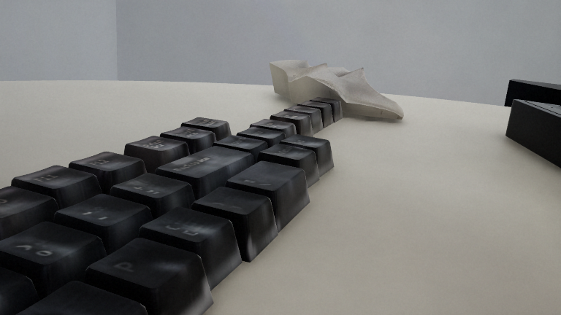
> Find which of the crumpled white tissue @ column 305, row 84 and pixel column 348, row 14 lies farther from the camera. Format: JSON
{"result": "pixel column 348, row 14"}
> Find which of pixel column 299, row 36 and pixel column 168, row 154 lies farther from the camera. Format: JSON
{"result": "pixel column 299, row 36"}
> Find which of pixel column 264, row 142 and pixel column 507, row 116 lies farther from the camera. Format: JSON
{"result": "pixel column 507, row 116"}
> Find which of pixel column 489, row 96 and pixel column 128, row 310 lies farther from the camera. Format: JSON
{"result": "pixel column 489, row 96"}
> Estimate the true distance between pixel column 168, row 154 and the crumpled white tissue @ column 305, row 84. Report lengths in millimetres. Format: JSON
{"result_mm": 158}
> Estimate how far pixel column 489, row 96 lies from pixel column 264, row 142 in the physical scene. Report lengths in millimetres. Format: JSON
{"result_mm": 1526}
